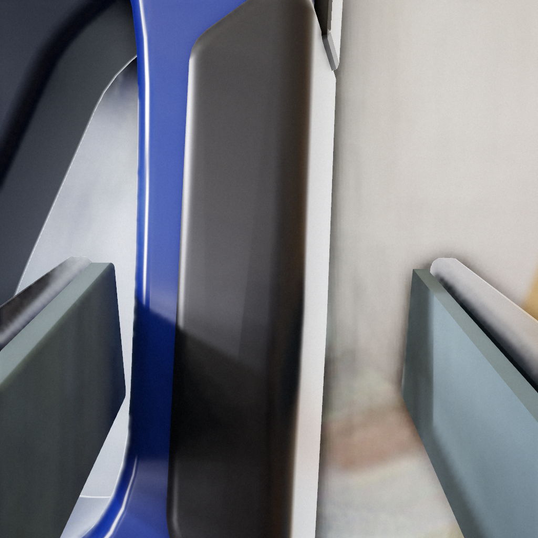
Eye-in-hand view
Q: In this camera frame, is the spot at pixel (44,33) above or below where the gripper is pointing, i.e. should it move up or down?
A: Move up in the image.
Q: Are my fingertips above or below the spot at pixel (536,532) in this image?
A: In the image, the fingertips are above the spot at pixel (536,532).
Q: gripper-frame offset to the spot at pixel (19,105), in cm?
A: Estimate: 3.5 centimetres left, 3.2 centimetres up and 1.0 centimetres forward.
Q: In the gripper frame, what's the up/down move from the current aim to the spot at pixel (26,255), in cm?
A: Estimate: 0.7 centimetres up.
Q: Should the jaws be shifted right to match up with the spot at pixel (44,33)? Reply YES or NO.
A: NO
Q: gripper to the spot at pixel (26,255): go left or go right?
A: Going by the photo, left.
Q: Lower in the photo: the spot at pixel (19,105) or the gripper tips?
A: The gripper tips are lower in the photo.
